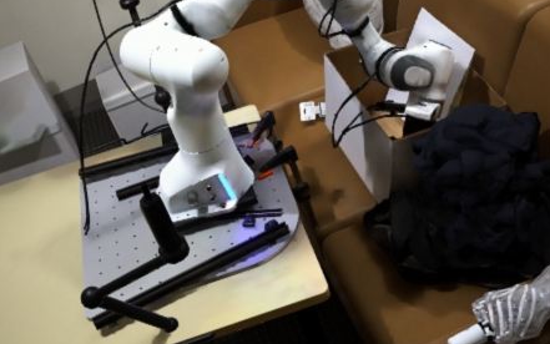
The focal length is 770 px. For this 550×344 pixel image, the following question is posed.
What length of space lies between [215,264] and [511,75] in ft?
2.859

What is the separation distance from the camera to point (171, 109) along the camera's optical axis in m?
1.536

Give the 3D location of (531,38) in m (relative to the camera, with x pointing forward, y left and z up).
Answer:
(1.785, -0.598, 0.312)

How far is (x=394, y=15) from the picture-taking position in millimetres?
2413

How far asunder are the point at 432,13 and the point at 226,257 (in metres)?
1.028

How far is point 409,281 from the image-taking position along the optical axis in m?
1.803

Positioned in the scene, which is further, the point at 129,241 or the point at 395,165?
the point at 395,165

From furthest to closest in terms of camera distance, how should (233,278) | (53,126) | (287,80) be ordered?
(53,126) → (287,80) → (233,278)

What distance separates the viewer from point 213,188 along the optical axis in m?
1.615

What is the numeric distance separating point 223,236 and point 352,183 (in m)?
0.587

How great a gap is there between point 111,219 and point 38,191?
0.280 metres

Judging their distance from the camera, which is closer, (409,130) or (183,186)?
(183,186)

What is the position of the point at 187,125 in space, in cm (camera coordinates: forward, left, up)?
(151.9, 17.2, 9.2)

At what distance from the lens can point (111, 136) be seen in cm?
338.4

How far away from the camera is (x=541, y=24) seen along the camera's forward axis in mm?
1765

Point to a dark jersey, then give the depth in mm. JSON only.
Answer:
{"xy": [494, 177], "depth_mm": 1586}

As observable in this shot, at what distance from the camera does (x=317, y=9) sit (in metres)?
2.511

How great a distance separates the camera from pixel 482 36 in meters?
1.947
